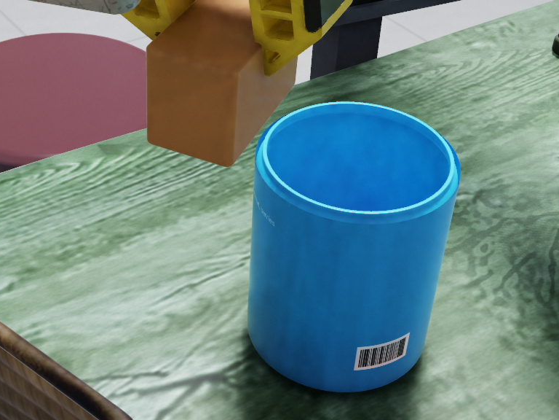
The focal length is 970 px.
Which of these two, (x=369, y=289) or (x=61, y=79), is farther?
(x=61, y=79)

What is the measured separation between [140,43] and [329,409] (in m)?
1.881

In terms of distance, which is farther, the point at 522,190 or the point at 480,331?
the point at 522,190

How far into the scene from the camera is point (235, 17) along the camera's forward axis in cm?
34.9

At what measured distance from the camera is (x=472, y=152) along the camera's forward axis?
0.662m

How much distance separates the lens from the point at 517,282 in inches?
22.09

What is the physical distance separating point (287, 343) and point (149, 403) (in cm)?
7.4

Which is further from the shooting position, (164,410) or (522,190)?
(522,190)

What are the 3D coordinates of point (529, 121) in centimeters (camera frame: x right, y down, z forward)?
(17.9, -6.3, 69.6)

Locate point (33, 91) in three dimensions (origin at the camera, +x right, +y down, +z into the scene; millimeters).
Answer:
(-318, -153, 1247)

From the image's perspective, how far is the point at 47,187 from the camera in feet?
1.986

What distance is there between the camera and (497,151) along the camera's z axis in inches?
26.15

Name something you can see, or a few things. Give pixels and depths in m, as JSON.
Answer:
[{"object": "blue canister", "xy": [356, 266], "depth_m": 0.432}]

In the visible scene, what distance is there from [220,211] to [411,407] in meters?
0.180

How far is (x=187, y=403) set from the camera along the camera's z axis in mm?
478

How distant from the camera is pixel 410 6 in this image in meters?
0.813

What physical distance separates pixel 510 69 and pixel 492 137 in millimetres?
99

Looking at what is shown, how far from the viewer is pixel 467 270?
1.859ft
